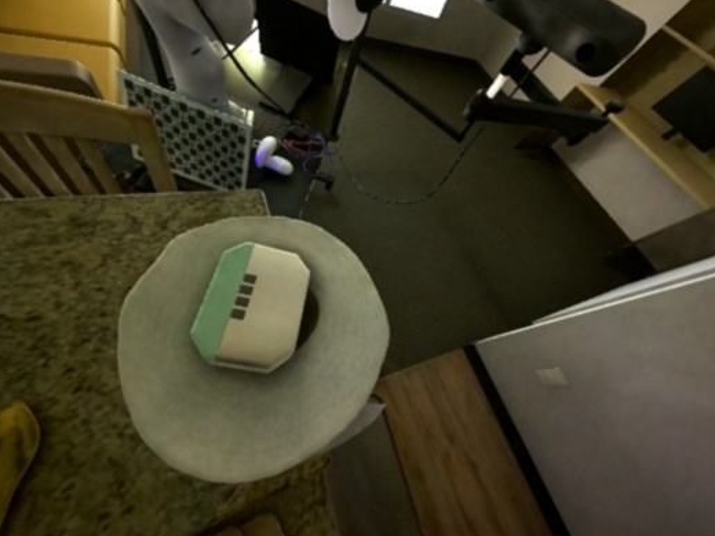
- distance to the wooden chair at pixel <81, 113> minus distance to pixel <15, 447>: 16.0 cm
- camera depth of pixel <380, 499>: 59.7 cm
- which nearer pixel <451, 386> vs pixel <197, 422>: Pixel <197, 422>
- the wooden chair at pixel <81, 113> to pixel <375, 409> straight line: 62.2 cm
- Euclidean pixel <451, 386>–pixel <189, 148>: 165.3 cm
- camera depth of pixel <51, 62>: 80.5 cm
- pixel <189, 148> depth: 63.4 cm
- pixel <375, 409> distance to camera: 14.1 cm
